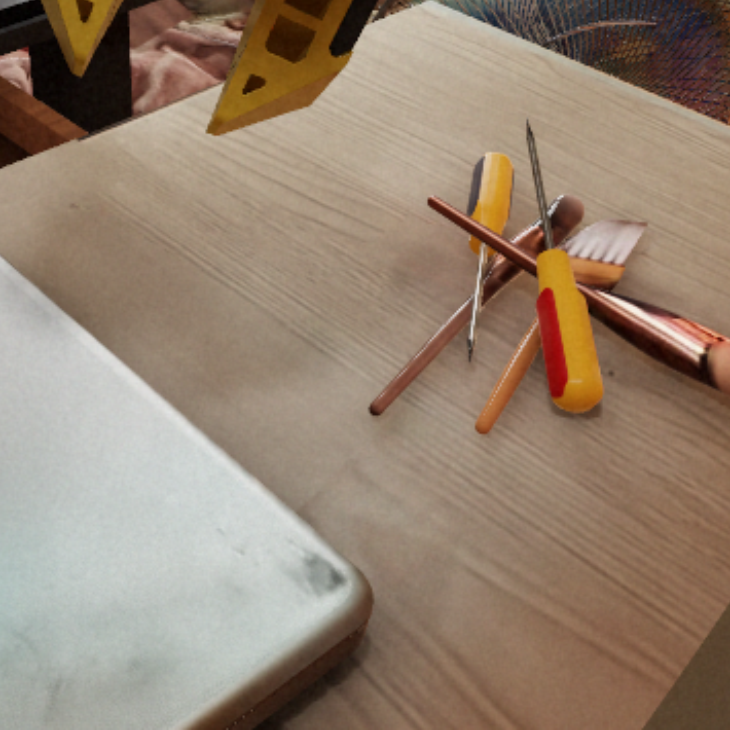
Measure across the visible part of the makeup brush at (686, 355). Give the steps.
Actual size ≈ 1.8 cm
Edge pixels: (679, 374), (699, 325)
Size in the image = √((699 − 679)² + (374 − 325)²) = 53 px
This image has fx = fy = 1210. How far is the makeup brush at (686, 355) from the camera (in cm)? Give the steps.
Depth = focal length × actual size ÷ size in the image = 1210 × 1.8 ÷ 53 = 41.1 cm
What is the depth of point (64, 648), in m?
0.296
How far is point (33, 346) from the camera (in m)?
0.388
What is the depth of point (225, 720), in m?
0.284
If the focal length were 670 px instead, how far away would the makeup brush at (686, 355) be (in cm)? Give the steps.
Depth = focal length × actual size ÷ size in the image = 670 × 1.8 ÷ 53 = 22.8 cm
